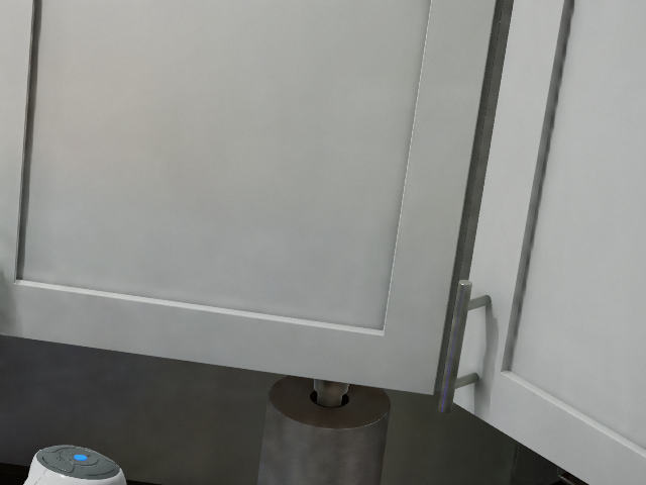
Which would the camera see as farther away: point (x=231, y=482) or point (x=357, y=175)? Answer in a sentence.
Between point (x=231, y=482) and point (x=357, y=175), the more distant from the lens is point (x=231, y=482).
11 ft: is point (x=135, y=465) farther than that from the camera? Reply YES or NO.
NO.
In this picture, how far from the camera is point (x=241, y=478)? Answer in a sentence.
From the lens, point (x=241, y=478) is about 8.0 ft away.
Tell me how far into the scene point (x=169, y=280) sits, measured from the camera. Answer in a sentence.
In this image, the depth of point (x=169, y=280) is roughly 6.5 ft.
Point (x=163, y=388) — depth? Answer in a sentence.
The estimated depth of point (x=163, y=388) from the camera is 7.8 ft.
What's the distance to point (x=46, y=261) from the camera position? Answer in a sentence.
Point (x=46, y=261) has a depth from the camera of 6.5 ft.
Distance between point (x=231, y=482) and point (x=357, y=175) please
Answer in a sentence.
As the crow flies, point (x=231, y=482) to point (x=357, y=175) is 2.0 ft.
